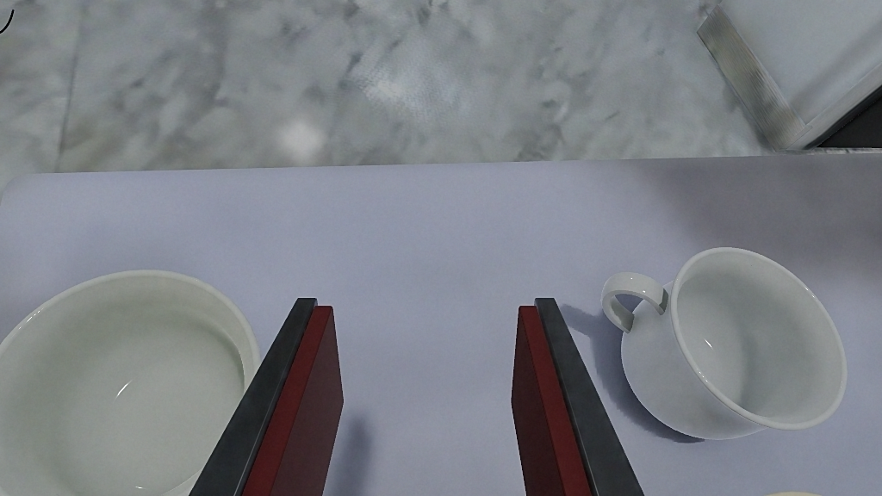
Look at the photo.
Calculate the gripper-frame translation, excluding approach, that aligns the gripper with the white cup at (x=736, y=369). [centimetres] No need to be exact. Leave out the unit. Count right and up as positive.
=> 16, -13
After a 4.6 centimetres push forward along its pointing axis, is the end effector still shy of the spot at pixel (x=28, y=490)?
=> No
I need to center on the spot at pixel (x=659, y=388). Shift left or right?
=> right
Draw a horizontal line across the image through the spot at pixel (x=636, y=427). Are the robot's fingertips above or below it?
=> Above
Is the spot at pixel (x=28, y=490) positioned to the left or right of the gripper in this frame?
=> left
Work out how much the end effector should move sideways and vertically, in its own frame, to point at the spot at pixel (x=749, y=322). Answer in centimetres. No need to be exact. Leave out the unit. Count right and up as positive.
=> 17, -10
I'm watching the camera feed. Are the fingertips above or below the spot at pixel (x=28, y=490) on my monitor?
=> Above
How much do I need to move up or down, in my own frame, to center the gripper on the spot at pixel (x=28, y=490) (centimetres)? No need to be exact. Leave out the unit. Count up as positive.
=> -7
